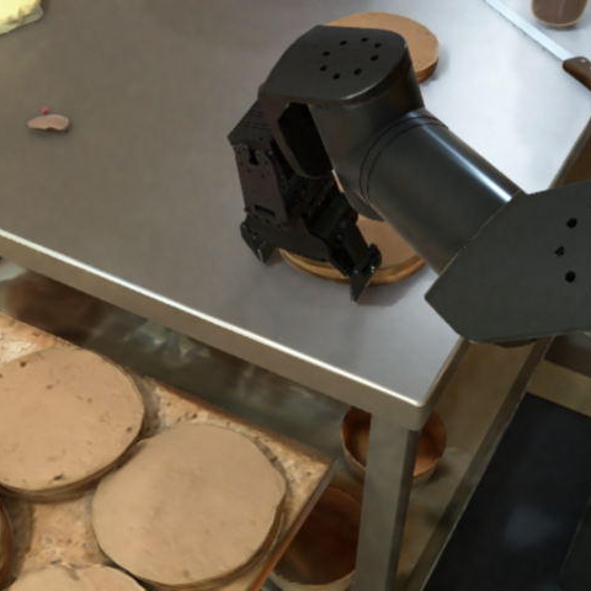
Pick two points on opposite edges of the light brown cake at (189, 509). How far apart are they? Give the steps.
Real size ≈ 15.7 cm
Edge pixels: (129, 571), (255, 444)
Size in the image = √((255 - 129)² + (571 - 444)²) = 179 px
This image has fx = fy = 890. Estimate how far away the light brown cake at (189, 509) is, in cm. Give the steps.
Distance from the camera = focal length × real size / size in the image = 890 × 15.7 / 179 = 78.1 cm
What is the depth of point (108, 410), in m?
0.822
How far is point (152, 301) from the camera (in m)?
0.851
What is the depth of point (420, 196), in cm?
55.0
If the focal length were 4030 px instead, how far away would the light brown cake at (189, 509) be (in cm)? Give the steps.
Distance from the camera = focal length × real size / size in the image = 4030 × 15.7 / 179 = 353.5 cm
